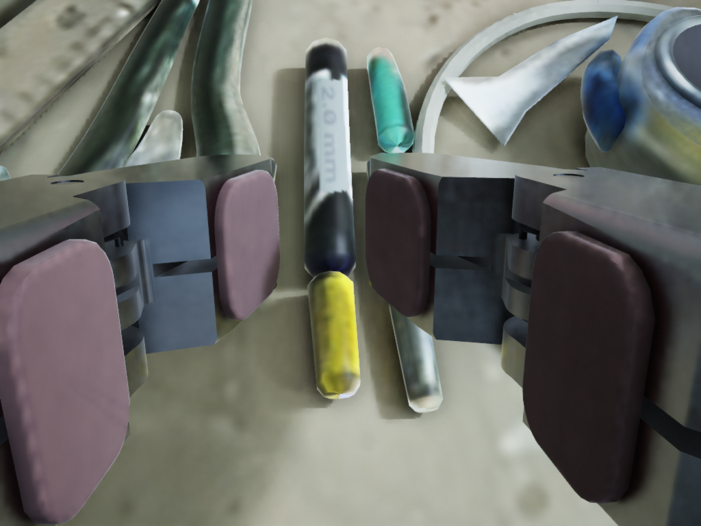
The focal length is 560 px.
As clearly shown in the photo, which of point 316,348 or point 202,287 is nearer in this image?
point 202,287

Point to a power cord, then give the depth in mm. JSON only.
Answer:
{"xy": [507, 23], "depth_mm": 246}

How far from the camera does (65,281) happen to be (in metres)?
0.061

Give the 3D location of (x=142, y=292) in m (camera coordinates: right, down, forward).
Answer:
(-0.038, 0.005, 0.103)

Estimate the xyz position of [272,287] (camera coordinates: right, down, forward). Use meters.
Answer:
(-0.019, 0.006, 0.136)

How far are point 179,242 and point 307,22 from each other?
0.184m

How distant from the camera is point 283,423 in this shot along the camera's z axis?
0.539 feet

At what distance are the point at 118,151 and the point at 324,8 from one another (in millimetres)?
121

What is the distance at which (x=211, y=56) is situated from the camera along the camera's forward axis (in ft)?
0.743

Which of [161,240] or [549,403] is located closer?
[549,403]

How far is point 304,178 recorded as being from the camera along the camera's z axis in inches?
7.67

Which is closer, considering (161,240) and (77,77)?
(161,240)

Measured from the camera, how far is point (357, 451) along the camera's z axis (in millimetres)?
161

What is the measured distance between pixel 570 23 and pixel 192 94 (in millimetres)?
175

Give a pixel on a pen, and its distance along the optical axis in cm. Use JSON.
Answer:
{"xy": [391, 116], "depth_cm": 20.9}

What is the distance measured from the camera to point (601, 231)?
0.064m

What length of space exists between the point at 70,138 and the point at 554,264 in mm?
204

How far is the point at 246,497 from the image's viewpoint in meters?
0.154

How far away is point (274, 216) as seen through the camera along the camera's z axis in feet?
0.441
